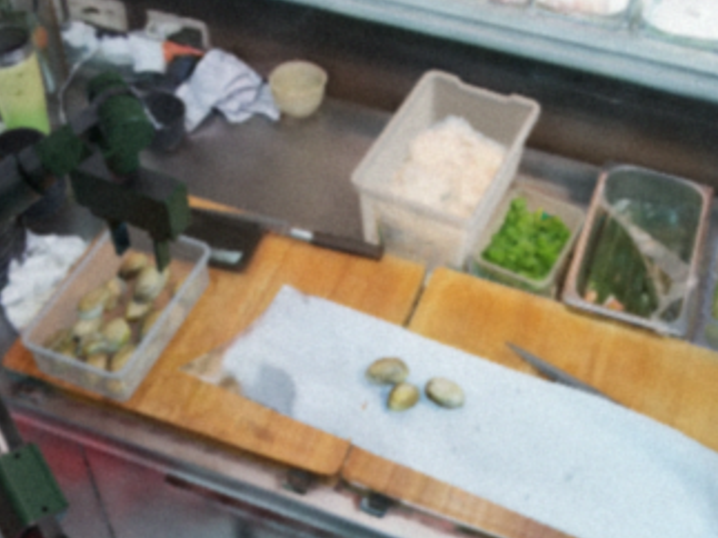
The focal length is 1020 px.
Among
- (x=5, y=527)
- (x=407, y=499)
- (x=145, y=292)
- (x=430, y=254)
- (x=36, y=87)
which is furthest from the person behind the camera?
(x=36, y=87)

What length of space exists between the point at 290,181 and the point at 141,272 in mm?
347

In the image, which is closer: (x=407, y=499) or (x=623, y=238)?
(x=407, y=499)

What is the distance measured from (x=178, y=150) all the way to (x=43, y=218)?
10.15 inches

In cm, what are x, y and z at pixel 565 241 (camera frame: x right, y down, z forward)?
(31.8, -4.3, 155.3)

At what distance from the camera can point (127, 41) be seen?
1.833m

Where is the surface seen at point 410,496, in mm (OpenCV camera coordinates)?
(64, 283, 1285)

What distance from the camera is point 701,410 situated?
136.9cm

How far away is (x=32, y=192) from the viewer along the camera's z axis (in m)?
1.168

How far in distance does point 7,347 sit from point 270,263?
0.392 metres

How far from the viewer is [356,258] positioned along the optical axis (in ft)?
5.039

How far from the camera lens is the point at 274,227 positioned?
156.6cm

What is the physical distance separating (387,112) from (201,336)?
23.70 inches

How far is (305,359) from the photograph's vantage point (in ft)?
4.637

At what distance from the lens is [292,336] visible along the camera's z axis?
143.9cm

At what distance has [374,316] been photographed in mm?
1463

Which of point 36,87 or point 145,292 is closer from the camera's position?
point 145,292
